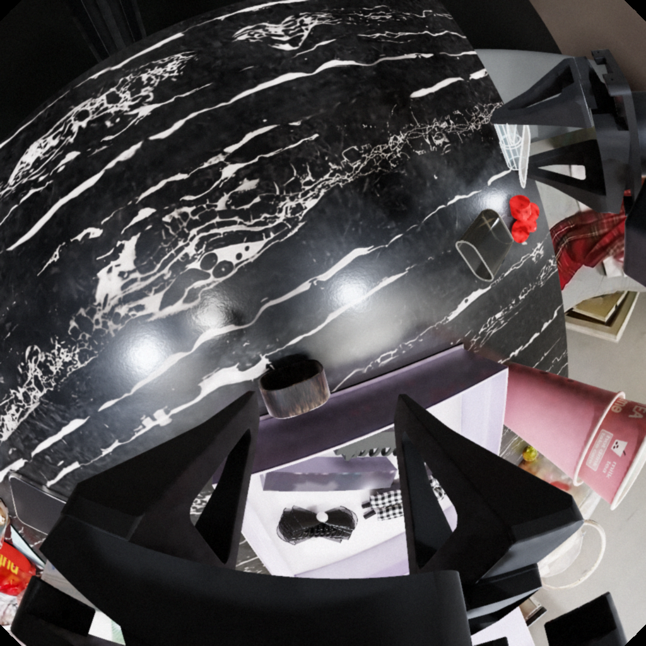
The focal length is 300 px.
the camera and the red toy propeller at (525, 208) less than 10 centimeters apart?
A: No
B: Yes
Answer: A
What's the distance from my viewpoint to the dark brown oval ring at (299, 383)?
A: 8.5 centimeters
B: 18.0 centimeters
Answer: B
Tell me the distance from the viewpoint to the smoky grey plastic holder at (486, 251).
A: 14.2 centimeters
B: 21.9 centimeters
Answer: B
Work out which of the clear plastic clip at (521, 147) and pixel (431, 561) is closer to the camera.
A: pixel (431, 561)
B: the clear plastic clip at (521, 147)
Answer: A
